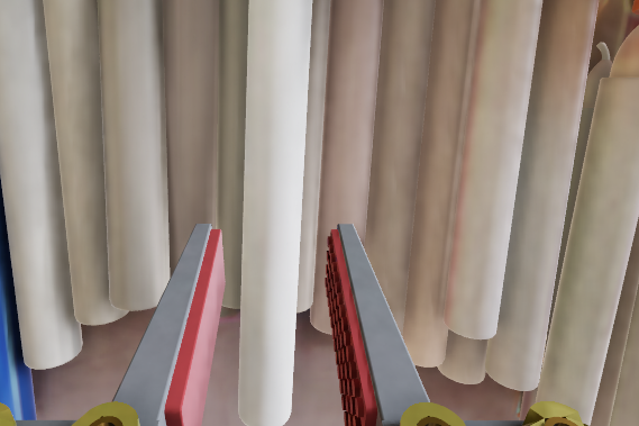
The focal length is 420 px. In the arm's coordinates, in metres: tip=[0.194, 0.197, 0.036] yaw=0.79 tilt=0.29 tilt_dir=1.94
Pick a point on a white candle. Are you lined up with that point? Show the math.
White candle: pixel (595, 213)
Spot straight below the gripper: (264, 226)
Gap right in the image ≈ 0.143 m
Gap up in the image ≈ -0.001 m
Image right, in the arm's axes = (cos(yaw), sin(yaw)) = (cos(0.79), sin(0.79)) = (0.704, 0.710)
Image up, in the arm's axes = (-sin(yaw), cos(yaw)) = (-0.710, 0.704)
Move = gap right * image right + gap up * image up = 0.143 * (0.704, 0.710) + (-0.001) * (-0.710, 0.704) = (0.101, 0.101) m
New position = tip + move = (0.194, 0.197) + (0.101, 0.101) = (0.295, 0.298) m
Length of the move = sqrt(0.101^2 + 0.101^2) = 0.143 m
Lined up (within 0.02 m)? 0.143 >= 0.02, so no
